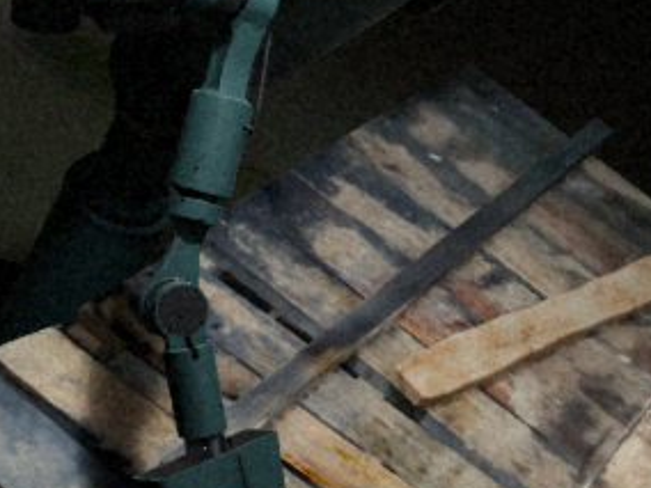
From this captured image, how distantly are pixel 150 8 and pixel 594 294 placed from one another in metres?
0.713

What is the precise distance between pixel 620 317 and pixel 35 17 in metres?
0.887

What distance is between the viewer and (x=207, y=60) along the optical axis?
2.131 m

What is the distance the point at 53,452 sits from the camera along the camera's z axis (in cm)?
170.4

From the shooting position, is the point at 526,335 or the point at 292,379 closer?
the point at 292,379

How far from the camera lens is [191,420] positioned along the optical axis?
5.161 ft

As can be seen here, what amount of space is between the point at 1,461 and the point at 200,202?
0.322 metres

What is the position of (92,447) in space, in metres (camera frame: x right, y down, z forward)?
(-0.230, 0.202, 1.731)

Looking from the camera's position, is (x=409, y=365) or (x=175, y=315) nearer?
(x=175, y=315)

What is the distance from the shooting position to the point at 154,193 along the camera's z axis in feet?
7.943

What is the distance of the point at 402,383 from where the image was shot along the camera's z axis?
6.558 ft

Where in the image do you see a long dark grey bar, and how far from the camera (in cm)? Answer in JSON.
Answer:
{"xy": [289, 386], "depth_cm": 189.6}

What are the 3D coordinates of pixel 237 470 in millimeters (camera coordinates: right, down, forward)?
(-81, 207, 1597)

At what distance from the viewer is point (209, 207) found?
1.596 meters

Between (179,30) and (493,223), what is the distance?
1.642ft

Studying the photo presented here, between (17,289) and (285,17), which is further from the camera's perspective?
(17,289)

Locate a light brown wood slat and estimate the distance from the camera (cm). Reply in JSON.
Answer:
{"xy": [466, 351], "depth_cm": 207.8}

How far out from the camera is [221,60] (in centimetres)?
161.1

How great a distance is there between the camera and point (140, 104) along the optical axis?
7.467ft
